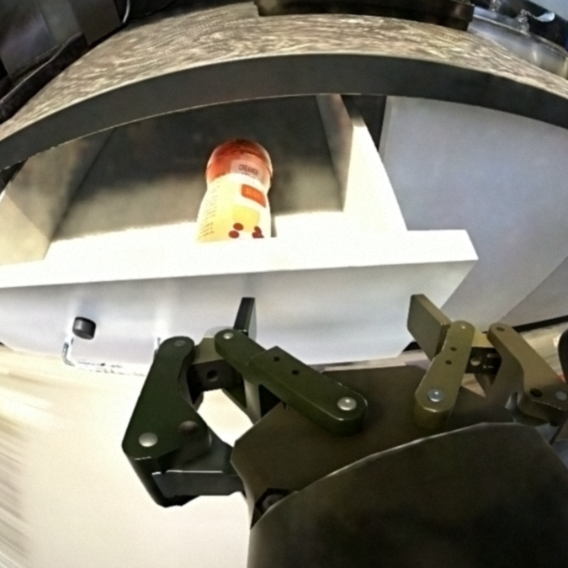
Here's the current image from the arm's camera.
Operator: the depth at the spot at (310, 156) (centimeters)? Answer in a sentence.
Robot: I'd say 38.5 centimetres.
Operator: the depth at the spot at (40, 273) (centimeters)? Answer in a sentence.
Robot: I'd say 14.2 centimetres.
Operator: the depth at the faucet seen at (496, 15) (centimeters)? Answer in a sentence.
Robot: I'd say 37.9 centimetres.
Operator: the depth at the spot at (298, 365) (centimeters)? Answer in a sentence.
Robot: I'd say 8.7 centimetres.
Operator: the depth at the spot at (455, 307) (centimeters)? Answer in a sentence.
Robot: I'd say 59.9 centimetres.
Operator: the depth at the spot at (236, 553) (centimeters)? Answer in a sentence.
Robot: I'd say 62.9 centimetres.
